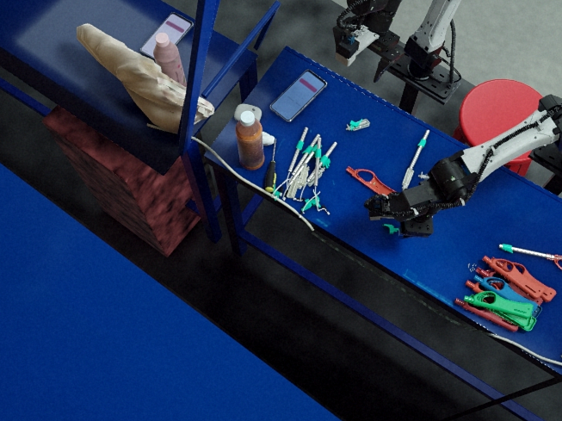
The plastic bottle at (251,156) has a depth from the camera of 1.56 m.
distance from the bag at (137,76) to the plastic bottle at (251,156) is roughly 0.33 m
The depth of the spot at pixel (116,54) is 1.57 m.
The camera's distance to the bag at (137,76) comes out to 1.56 m.
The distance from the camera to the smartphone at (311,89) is 1.71 m.
